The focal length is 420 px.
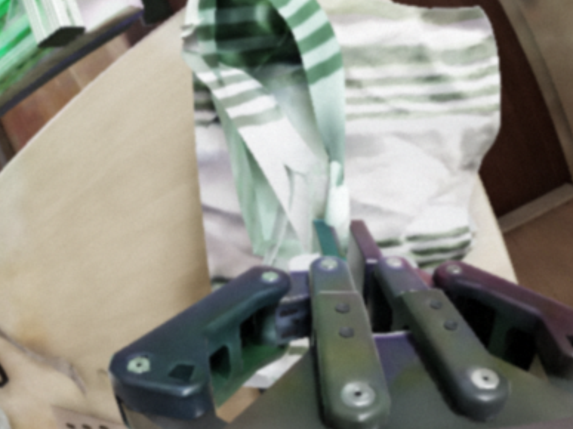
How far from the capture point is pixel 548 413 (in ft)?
0.217

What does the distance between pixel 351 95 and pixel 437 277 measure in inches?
6.71

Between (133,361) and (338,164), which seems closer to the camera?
(133,361)

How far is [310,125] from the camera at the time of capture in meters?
0.167

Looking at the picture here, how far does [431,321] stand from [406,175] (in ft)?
0.642

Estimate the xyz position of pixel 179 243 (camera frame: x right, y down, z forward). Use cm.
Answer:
(-8.6, 2.3, 32.8)

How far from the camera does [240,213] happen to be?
8.07 inches

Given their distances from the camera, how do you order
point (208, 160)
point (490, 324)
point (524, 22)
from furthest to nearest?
point (524, 22) → point (208, 160) → point (490, 324)

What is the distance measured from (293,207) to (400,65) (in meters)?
0.132

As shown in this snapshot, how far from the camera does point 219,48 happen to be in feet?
0.587

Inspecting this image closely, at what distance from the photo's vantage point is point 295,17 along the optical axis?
151mm

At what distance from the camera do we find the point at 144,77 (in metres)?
0.285

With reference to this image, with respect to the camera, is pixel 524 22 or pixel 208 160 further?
pixel 524 22

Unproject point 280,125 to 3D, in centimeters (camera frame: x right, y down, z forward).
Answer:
(-0.2, -3.8, 17.4)

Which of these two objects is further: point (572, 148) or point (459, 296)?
point (572, 148)

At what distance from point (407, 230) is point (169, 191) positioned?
0.180 m

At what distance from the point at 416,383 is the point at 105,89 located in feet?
0.991

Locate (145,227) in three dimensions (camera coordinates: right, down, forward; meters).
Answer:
(-0.115, 0.010, 0.328)

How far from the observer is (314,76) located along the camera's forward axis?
6.09 inches

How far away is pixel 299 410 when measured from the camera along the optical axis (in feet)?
0.240

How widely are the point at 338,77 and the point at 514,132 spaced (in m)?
1.156

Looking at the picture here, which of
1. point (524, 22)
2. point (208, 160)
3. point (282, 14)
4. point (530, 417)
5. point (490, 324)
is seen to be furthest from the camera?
point (524, 22)

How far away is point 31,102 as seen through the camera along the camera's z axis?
1314 mm
